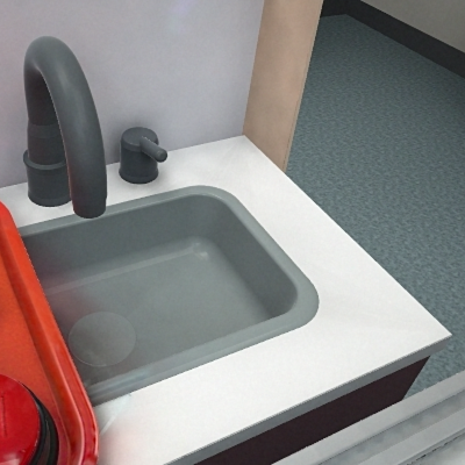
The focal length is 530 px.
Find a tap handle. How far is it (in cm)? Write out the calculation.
Position in the image: (133, 141)
Endpoints: (142, 183), (144, 128)
Size in pixels = sqrt((144 - 142)^2 + (183 - 128)^2) = 55 px
Physical size: about 5.1 cm
Depth = focal length * physical size / size in pixels = 530 * 5.1 / 55 = 49.1 cm
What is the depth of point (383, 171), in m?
1.893
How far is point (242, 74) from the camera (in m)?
0.535
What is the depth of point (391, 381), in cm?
40.9
